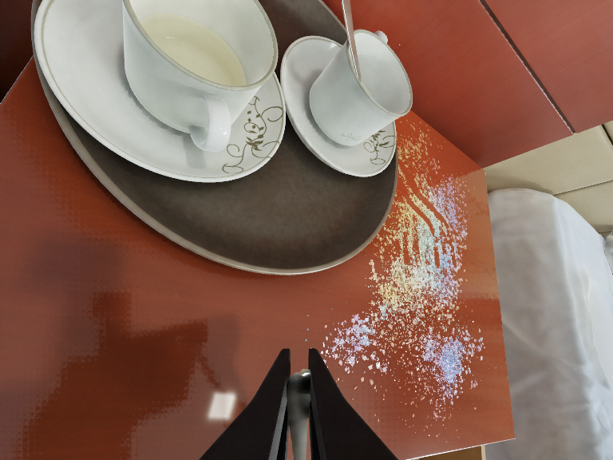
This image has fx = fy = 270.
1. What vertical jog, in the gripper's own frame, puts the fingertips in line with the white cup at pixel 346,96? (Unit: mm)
112 up
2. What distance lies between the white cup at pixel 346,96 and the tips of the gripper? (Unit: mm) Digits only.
180
